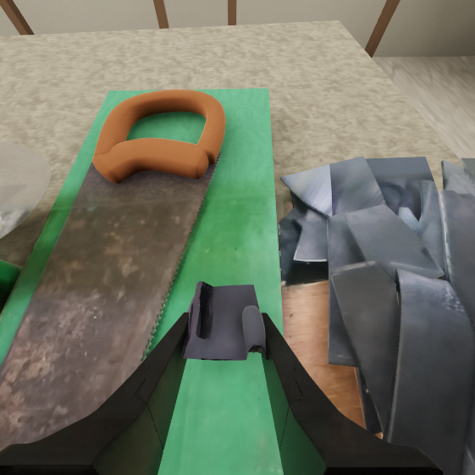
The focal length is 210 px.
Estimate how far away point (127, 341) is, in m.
0.159
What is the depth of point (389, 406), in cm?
11.4
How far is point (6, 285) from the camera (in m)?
0.183
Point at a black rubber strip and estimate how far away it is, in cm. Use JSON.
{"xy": [226, 313], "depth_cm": 11.8}
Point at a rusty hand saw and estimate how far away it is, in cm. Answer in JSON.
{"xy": [127, 198], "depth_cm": 21.8}
